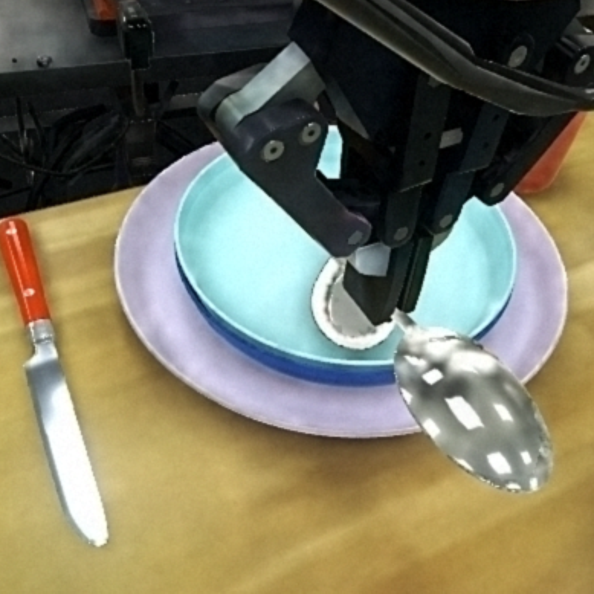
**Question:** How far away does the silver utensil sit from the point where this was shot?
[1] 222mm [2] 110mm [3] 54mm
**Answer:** 1

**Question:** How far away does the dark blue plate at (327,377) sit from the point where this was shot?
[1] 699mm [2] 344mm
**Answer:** 2

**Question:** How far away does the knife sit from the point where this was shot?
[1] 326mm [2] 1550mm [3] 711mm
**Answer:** 1

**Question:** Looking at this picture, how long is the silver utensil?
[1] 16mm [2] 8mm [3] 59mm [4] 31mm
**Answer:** 3

